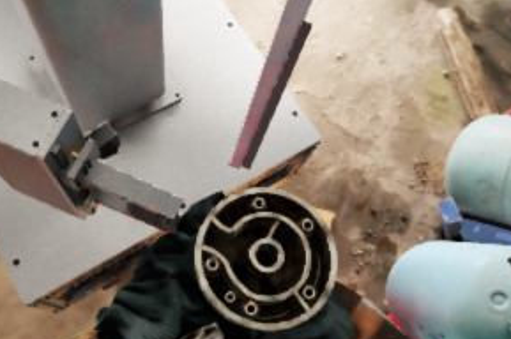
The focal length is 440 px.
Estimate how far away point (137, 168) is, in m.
0.670
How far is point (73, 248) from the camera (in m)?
0.624
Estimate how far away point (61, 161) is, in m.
0.327
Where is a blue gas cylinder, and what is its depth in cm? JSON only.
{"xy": [478, 302], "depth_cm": 74.8}
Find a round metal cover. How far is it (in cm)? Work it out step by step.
Position in the image: (255, 230)
Edge pixels: (194, 258), (337, 258)
Apparent span = 337 − 194 = 143 px
True span ≈ 12.2 cm
Depth = focal length × true span / apparent span = 440 × 12.2 / 143 = 37.5 cm
